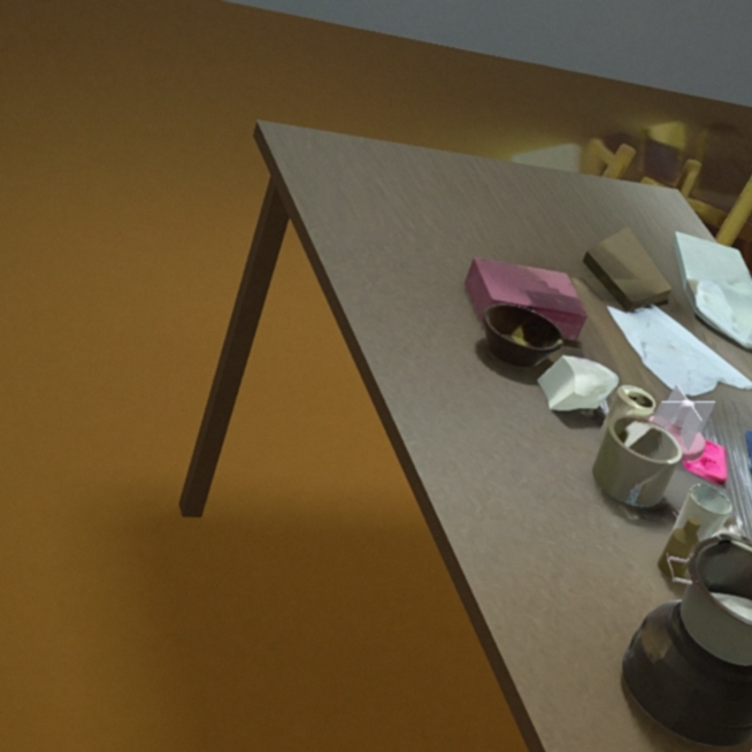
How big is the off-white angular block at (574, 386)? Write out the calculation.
Physical size ≈ 9.1 cm
Edge pixels: (552, 409), (598, 363)
Size in pixels = sqrt((598 - 552)^2 + (409 - 363)^2) = 65 px
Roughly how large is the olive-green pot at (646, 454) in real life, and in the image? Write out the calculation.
Physical size ≈ 9.8 cm
Edge pixels: (600, 443), (671, 477)
Size in pixels = sqrt((671 - 600)^2 + (477 - 443)^2) = 79 px
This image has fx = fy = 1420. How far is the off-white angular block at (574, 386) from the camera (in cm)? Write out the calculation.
Distance from the camera = focal length * physical size / size in pixels = 1420 * 9.1 / 65 = 198.8 cm
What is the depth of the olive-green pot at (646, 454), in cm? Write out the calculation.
Distance from the camera = focal length * physical size / size in pixels = 1420 * 9.8 / 79 = 176.2 cm
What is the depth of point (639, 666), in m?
1.455
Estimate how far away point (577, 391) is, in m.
1.864
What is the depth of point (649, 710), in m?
1.447
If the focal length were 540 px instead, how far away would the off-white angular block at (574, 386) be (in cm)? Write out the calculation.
Distance from the camera = focal length * physical size / size in pixels = 540 * 9.1 / 65 = 75.6 cm
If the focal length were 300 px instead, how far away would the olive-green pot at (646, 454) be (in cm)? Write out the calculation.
Distance from the camera = focal length * physical size / size in pixels = 300 * 9.8 / 79 = 37.2 cm
